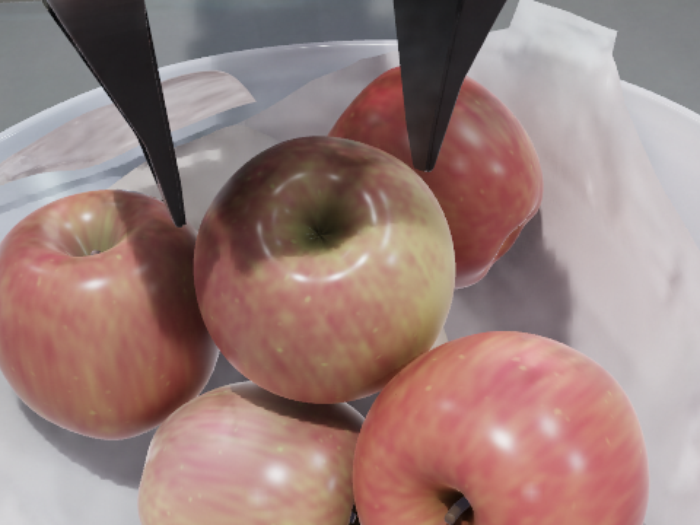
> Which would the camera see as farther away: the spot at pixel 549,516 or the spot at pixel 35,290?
the spot at pixel 35,290
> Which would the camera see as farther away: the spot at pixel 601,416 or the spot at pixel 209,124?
the spot at pixel 209,124
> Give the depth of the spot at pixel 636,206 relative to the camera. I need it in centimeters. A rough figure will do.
40 cm
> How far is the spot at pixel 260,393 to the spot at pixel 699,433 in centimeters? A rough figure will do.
14 cm
